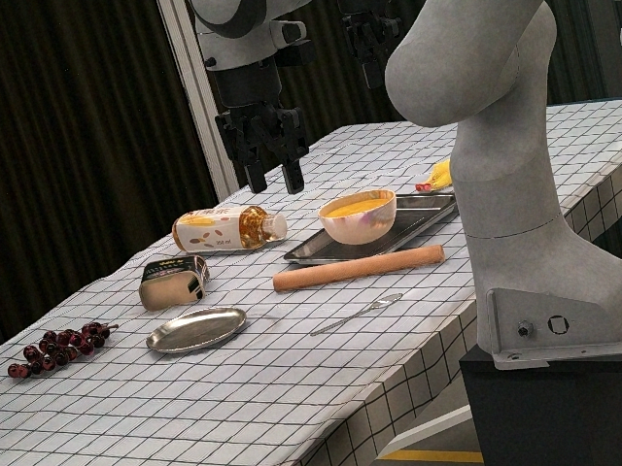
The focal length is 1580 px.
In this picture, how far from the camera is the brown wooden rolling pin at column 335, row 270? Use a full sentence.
The brown wooden rolling pin at column 335, row 270 is at a depth of 217 cm.
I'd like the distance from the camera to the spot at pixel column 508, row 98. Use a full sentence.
The distance between the lens and the spot at pixel column 508, row 98 is 172 cm.
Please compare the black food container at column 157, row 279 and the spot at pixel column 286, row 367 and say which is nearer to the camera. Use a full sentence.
When the black food container at column 157, row 279 and the spot at pixel column 286, row 367 are compared by distance to the camera, the closer is the spot at pixel column 286, row 367.
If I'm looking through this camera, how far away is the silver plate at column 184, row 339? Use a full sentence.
The range from the camera to the silver plate at column 184, row 339 is 212 cm.
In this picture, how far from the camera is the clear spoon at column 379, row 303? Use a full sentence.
The clear spoon at column 379, row 303 is at a depth of 205 cm.
